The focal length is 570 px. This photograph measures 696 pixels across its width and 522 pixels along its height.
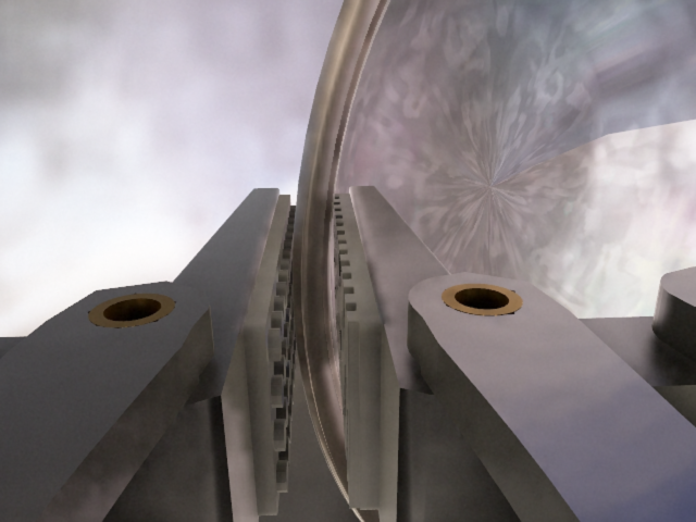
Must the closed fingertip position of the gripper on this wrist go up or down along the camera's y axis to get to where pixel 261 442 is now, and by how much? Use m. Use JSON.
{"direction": "down", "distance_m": 0.019}

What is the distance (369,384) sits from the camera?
0.054 metres

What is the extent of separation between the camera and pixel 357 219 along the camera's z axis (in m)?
0.083

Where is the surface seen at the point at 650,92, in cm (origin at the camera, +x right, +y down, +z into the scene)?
(9.2, -5.1, 17.4)

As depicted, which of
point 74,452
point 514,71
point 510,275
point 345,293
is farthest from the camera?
point 510,275

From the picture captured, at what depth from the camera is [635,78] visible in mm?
171

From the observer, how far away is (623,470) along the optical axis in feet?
0.083

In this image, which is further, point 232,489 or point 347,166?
point 347,166

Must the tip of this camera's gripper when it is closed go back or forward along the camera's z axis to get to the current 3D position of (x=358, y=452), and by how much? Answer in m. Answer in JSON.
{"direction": "back", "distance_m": 0.046}

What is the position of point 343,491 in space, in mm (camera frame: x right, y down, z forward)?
(-1, 37, 91)

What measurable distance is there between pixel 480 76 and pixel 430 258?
101mm

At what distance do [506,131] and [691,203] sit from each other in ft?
0.239

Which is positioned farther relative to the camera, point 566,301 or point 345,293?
point 566,301

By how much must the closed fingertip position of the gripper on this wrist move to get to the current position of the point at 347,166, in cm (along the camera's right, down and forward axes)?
(0.6, -2.0, 2.7)

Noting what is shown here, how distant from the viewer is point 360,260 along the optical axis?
6.8 centimetres

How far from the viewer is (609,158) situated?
185 millimetres

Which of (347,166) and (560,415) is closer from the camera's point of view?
(560,415)

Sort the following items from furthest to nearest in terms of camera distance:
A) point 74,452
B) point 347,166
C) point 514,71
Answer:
point 514,71 → point 347,166 → point 74,452

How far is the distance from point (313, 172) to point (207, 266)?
0.060ft

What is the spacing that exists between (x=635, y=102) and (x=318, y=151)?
144 mm

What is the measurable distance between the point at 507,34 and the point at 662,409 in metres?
0.140

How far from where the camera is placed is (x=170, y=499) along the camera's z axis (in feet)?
0.134

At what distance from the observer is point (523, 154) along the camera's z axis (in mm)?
169

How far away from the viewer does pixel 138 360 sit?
3.5 cm

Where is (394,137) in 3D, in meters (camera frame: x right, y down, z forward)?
(0.011, -0.030, 0.140)

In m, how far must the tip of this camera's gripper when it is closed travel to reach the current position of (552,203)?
0.106
